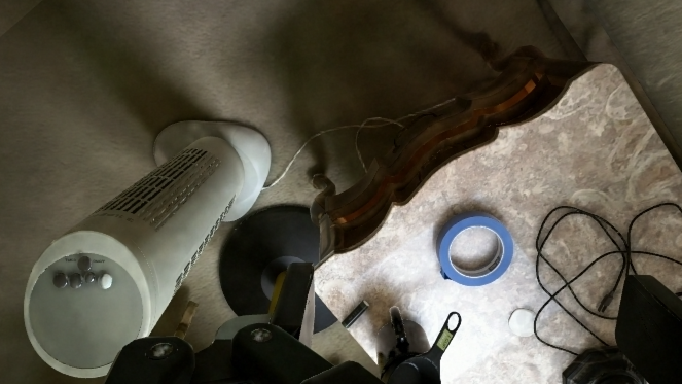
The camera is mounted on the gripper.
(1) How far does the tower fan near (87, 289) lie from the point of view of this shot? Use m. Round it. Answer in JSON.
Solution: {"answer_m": 0.63}
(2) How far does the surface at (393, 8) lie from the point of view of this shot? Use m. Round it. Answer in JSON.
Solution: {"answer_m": 1.25}
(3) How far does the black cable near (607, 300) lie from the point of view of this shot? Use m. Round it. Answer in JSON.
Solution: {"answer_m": 0.83}
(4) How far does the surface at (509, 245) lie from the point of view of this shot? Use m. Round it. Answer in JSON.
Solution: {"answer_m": 0.79}
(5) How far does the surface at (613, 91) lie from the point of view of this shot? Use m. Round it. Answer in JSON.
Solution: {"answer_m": 0.76}
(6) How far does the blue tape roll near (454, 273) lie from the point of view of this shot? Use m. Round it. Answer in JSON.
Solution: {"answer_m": 0.80}
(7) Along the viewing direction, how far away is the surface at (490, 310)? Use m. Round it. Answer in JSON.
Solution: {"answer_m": 0.84}
